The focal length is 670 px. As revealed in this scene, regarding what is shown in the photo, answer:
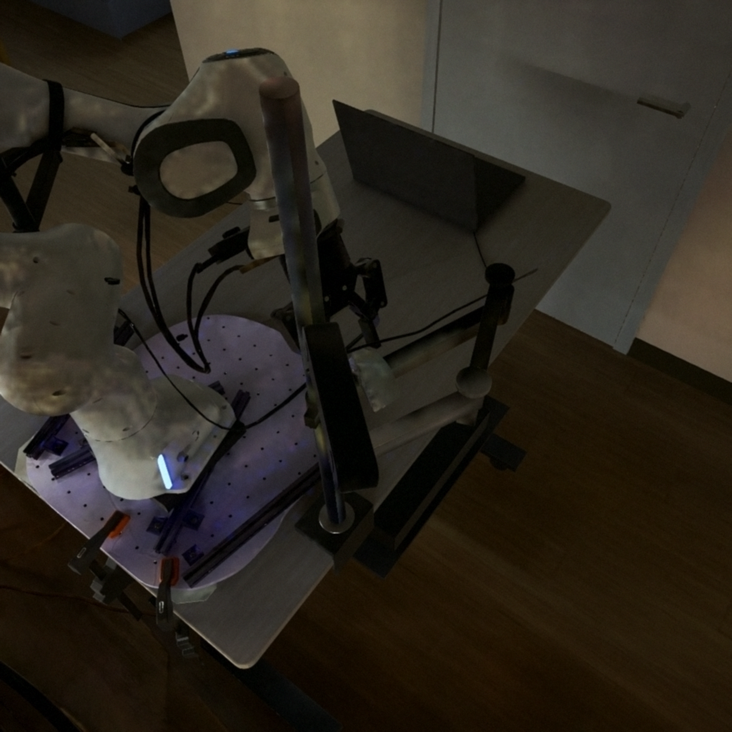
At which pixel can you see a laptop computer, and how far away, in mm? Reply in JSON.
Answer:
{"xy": [447, 179], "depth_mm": 1326}

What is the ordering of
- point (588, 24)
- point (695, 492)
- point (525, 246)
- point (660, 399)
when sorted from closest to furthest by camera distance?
1. point (525, 246)
2. point (588, 24)
3. point (695, 492)
4. point (660, 399)

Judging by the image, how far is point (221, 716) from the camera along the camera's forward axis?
6.033 ft

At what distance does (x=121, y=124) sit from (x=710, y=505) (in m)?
2.160

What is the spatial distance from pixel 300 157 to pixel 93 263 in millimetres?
391

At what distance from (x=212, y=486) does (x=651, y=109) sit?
1646 mm

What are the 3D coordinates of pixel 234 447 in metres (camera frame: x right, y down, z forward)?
(-0.217, 0.135, 1.101)

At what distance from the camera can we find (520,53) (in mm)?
2050

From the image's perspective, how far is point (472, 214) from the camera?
1.376 m

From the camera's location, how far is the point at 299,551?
0.999 m

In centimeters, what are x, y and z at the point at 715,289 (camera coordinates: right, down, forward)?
(113.7, -24.7, 217.3)

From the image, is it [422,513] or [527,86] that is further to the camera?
[527,86]

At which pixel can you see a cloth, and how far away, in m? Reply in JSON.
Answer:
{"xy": [363, 364], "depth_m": 0.756}

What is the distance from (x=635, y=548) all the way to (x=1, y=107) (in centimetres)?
207.4

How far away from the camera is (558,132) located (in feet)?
7.038

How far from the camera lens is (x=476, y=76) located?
7.217ft

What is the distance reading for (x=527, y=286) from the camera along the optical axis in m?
1.328

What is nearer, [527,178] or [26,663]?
[527,178]

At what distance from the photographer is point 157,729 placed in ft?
5.979
